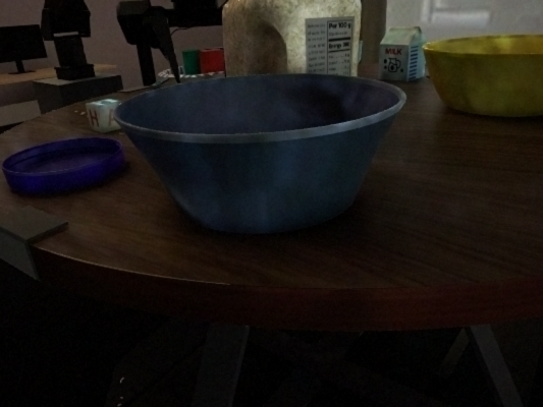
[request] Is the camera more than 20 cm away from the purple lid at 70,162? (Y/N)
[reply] Y
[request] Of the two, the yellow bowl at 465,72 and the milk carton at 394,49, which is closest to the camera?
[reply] Of the yellow bowl at 465,72 and the milk carton at 394,49, the lower depth value goes to the yellow bowl.
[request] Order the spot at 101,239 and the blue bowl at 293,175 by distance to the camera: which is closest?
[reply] Of the spot at 101,239 and the blue bowl at 293,175, nearest the camera position is the blue bowl at 293,175.
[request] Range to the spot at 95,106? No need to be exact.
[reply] Along the camera's viewing axis, the spot at 95,106 is 47 cm out.
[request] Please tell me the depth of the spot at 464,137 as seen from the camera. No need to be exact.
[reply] The estimated depth of the spot at 464,137 from the camera is 39 cm.
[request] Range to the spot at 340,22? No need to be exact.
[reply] The spot at 340,22 has a depth from the camera of 36 cm.
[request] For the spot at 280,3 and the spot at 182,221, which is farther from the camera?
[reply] Comparing the spot at 182,221 and the spot at 280,3, the more distant object is the spot at 280,3.
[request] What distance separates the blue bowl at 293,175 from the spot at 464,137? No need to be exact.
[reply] The actual distance between the blue bowl at 293,175 and the spot at 464,137 is close to 24 cm.
